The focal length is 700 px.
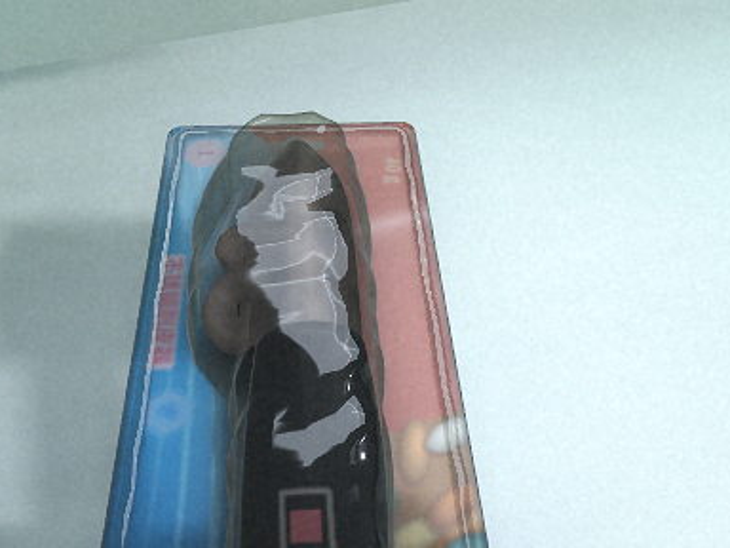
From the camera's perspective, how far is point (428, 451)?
0.149 meters

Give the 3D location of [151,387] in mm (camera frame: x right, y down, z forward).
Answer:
(-48, 25, 154)

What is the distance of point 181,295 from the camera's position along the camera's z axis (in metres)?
0.171

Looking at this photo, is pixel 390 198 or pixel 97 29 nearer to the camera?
pixel 390 198

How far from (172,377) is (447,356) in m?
0.063

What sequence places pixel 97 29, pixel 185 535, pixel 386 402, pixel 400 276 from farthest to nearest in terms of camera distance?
pixel 97 29 → pixel 400 276 → pixel 386 402 → pixel 185 535

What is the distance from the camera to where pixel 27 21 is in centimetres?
22.0

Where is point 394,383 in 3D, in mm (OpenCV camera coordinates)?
(7, 25, 159)

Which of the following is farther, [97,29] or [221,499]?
[97,29]

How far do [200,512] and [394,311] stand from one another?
0.064m

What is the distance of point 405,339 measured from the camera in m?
0.166

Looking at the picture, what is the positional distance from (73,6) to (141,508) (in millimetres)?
165

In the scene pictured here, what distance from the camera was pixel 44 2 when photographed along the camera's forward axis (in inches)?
8.56

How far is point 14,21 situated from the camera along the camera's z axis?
0.717 ft

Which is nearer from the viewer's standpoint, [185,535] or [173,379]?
[185,535]

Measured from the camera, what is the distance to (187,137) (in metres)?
0.207

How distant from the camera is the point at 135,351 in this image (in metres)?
0.160

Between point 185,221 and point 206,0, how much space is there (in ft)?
0.307

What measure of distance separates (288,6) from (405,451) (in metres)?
0.170

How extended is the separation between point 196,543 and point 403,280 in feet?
0.258

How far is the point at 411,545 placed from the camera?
136mm

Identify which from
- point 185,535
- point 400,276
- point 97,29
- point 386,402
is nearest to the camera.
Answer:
point 185,535

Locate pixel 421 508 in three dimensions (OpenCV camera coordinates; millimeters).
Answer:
(11, 47, 141)
